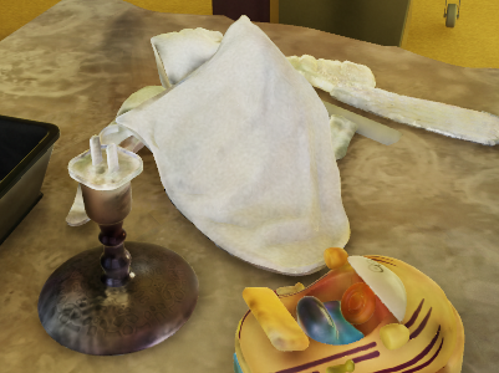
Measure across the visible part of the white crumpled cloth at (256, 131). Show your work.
Physical span: about 13.1 cm
Endpoints: (189, 220), (300, 73)
Span in the image = sqrt((300 - 189)^2 + (220 - 73)^2) = 184 px
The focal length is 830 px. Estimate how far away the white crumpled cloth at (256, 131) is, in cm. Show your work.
Distance from the camera = focal length * physical span / span in the image = 830 * 13.1 / 184 = 59.1 cm
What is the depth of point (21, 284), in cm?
50.6
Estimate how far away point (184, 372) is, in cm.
45.0
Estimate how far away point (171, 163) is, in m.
0.56
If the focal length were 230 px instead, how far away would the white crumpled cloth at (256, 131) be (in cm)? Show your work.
Distance from the camera = focal length * physical span / span in the image = 230 * 13.1 / 184 = 16.4 cm
